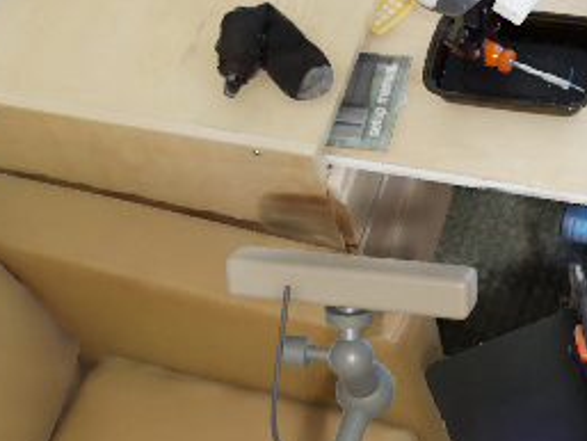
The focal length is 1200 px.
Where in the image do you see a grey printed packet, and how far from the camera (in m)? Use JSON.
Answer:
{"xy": [378, 99], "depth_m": 1.583}

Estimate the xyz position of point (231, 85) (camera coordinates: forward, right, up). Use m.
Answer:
(1.570, -0.078, 0.172)

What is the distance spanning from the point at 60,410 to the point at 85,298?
20.8 cm

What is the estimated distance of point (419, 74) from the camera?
1.597m

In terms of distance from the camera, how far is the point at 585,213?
7.095 feet

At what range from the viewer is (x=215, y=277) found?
58.73 inches

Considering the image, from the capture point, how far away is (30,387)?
168.0cm

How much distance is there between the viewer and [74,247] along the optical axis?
61.56 inches

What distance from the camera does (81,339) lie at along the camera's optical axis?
1.813 meters

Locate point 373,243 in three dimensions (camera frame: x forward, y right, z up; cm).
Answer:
(176.2, 11.8, -3.4)

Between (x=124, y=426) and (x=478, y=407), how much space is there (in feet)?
2.030

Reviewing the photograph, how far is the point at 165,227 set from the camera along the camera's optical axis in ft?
5.085

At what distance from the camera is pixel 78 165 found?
174.3cm
